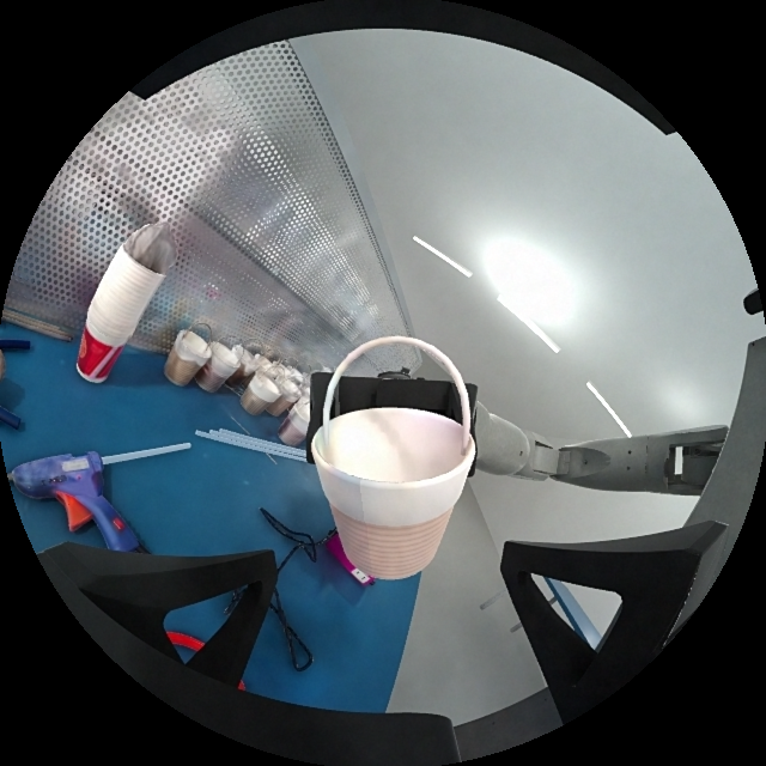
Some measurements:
The gripper tips — how far from the small bucket at column 193, row 357?
Measured at the fingertips, my distance to the small bucket at column 193, row 357 is 423 mm.

The gripper tips — how far from pixel column 376, row 341?
Measured at the fingertips, my distance to pixel column 376, row 341 is 92 mm.

The gripper tips — how far from the blue hot glue gun at column 93, row 467?
Measured at the fingertips, my distance to the blue hot glue gun at column 93, row 467 is 274 mm.

The gripper tips — how far from the cup basket at column 358, row 461?
Measured at the fingertips, my distance to the cup basket at column 358, row 461 is 76 mm.

The gripper tips — how far from pixel column 90, row 419?
Measured at the fingertips, my distance to pixel column 90, row 419 is 346 mm.

The gripper tips — how far from pixel column 380, row 599?
Measured at the fingertips, my distance to pixel column 380, row 599 is 377 mm.

